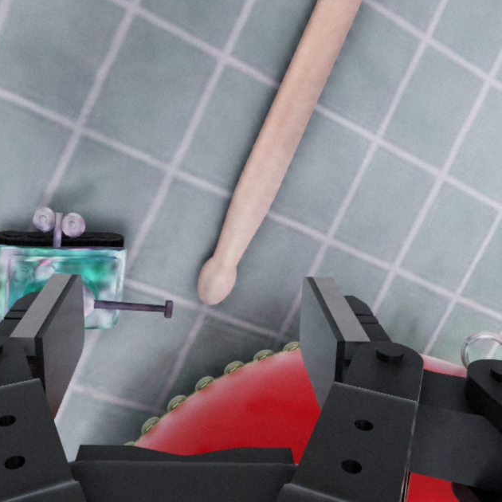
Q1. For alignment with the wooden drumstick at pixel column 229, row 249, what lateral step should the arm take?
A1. 13 millimetres right

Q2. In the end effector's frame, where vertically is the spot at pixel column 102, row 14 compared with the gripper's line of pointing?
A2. 78 millimetres up

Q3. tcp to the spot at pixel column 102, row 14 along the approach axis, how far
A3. 73 millimetres

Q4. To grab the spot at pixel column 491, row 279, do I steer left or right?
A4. Right

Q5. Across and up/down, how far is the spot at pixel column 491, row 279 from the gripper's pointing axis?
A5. 140 millimetres right, 40 millimetres down

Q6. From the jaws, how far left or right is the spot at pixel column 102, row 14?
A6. 32 millimetres left

